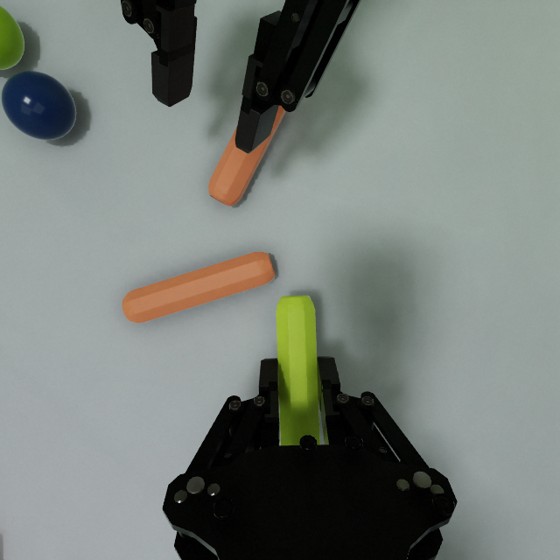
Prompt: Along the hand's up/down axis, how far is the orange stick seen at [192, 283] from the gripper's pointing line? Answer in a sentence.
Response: In the wrist view, the vertical jog that puts the tool tip in line with the orange stick seen at [192, 283] is 29 millimetres up.

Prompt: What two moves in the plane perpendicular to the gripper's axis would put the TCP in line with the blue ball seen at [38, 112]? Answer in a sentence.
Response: The lateral and vertical move bringing the gripper in line with the blue ball seen at [38, 112] is 130 millimetres left and 109 millimetres up.

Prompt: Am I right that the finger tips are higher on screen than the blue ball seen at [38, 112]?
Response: No.

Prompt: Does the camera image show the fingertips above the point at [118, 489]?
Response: Yes.

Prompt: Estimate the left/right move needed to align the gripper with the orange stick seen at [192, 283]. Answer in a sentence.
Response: The arm's lateral step to align the jaws with the orange stick seen at [192, 283] is 55 millimetres left.

